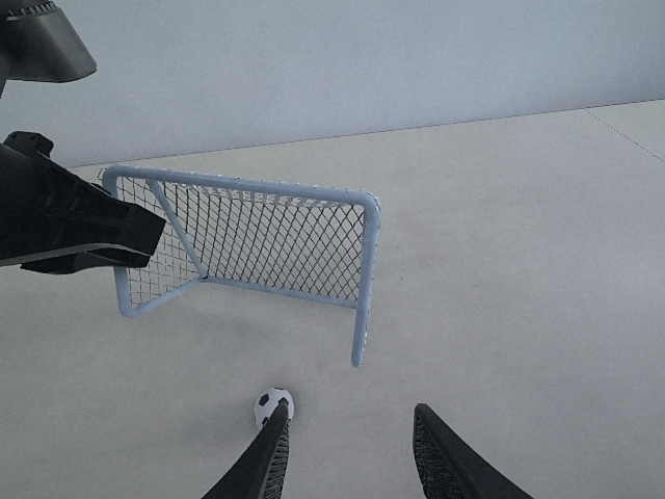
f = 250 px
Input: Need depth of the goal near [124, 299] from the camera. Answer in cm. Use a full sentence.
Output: From where the picture was taken, the goal near [124, 299] is about 20.0 centimeters away.
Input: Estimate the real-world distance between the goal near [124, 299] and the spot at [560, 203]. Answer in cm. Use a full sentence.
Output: The goal near [124, 299] and the spot at [560, 203] sit about 56.1 centimeters from each other.
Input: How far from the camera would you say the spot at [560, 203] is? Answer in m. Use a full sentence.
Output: The camera sees the spot at [560, 203] at a depth of 0.391 meters.
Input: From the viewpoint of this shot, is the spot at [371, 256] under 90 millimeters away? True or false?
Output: False
